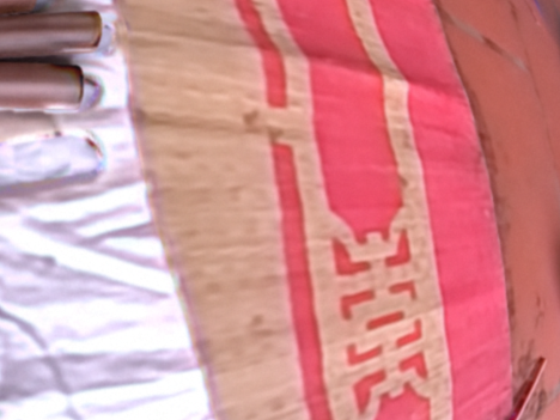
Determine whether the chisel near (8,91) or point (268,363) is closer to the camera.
It's the chisel near (8,91).
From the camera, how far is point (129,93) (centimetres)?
Looks like 21.9 cm.
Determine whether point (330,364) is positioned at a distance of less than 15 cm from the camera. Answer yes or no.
No
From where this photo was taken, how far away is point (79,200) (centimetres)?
Maybe 19.7 cm.
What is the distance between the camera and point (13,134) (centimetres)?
Close to 17.9 cm.
